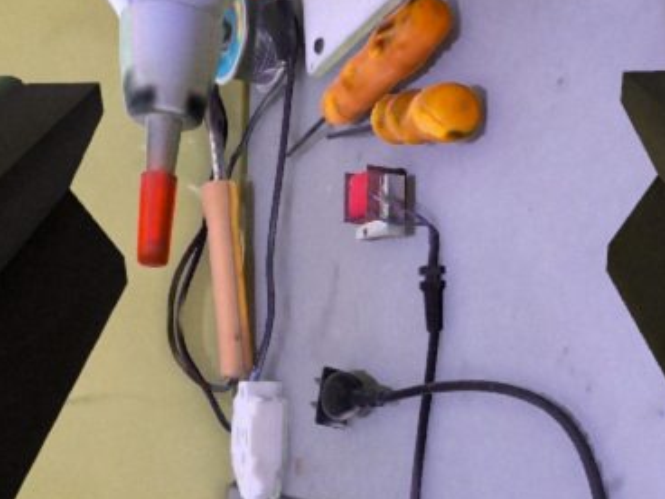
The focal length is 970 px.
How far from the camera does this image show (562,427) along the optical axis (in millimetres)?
319

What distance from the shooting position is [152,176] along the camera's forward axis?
158mm

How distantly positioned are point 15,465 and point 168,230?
0.089 meters

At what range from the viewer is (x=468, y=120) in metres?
0.374

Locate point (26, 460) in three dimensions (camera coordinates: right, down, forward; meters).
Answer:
(-0.022, 0.015, 0.072)

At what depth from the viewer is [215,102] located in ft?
1.912

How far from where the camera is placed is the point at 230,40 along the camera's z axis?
57.1cm

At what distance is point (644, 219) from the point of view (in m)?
0.095

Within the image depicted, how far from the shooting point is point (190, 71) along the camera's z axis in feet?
0.524

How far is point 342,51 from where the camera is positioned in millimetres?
488

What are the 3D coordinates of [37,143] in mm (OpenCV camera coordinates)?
(-23, -8, 77)

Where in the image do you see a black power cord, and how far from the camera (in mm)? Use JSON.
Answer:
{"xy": [337, 407], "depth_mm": 433}
